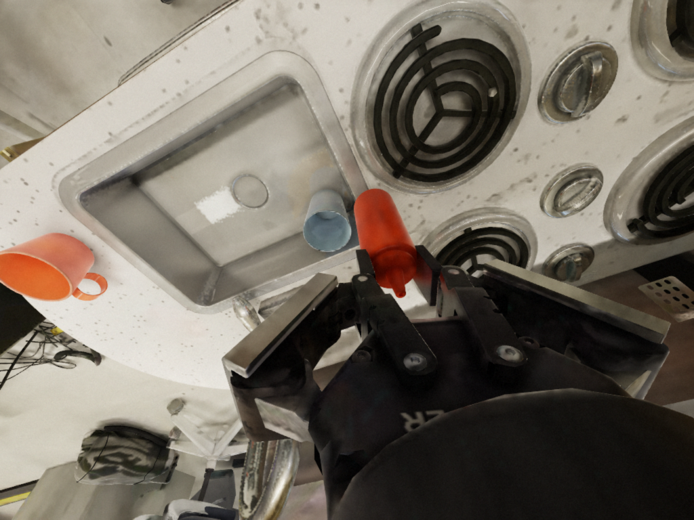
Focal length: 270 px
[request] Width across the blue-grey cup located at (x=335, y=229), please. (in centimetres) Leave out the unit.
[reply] 4.3
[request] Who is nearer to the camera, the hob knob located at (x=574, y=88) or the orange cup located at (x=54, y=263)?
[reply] hob knob
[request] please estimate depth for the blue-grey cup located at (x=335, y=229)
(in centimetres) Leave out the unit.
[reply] 31.2
